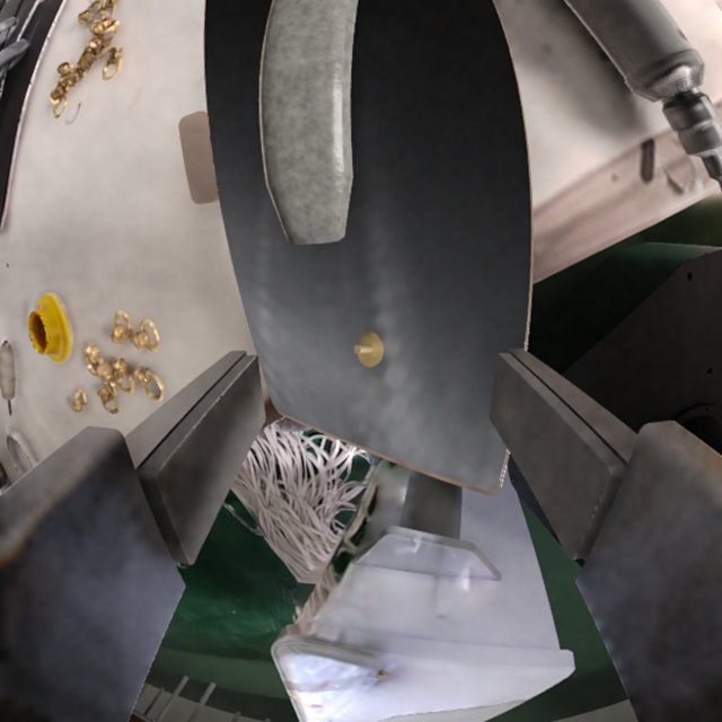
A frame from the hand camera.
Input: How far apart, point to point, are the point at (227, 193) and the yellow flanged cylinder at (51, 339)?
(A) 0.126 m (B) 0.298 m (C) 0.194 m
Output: C
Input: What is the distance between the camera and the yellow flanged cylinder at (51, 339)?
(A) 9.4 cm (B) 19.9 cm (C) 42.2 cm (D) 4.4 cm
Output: B
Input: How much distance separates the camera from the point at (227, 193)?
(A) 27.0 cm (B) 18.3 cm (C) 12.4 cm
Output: C
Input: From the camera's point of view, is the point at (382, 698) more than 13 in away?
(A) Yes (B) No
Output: A
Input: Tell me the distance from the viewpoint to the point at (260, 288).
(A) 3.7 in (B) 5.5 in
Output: B
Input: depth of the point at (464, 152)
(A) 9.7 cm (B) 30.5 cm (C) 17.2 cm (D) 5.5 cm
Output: A
